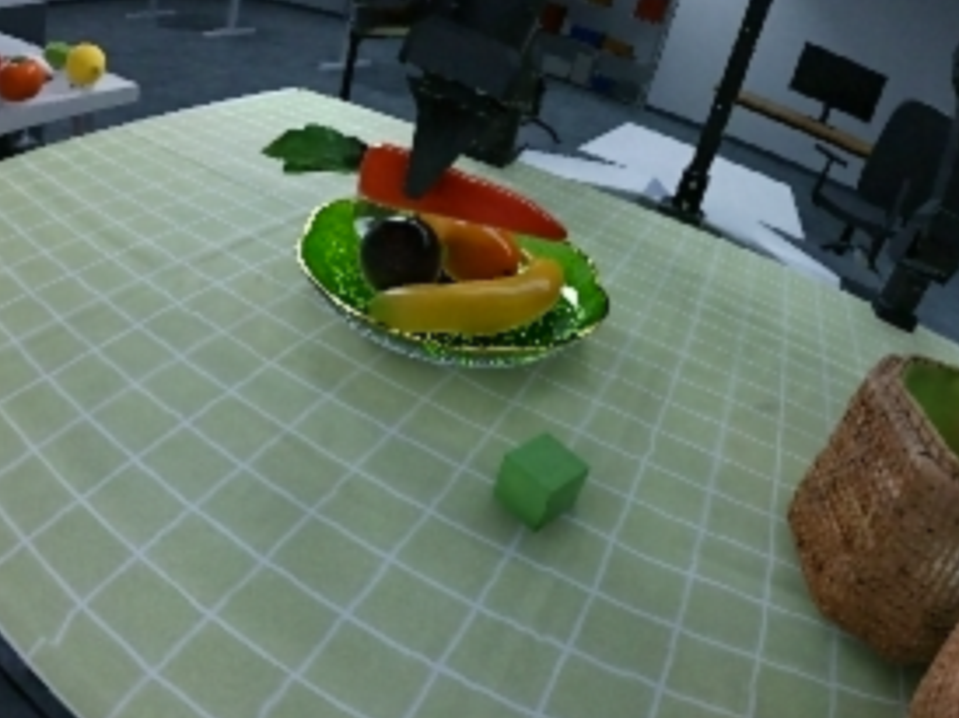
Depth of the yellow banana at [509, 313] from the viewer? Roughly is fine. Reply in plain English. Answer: Approximately 45 centimeters.
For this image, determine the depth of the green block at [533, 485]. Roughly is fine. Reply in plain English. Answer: 31 centimeters, roughly.
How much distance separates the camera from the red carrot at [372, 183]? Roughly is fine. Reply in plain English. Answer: Roughly 37 centimeters.
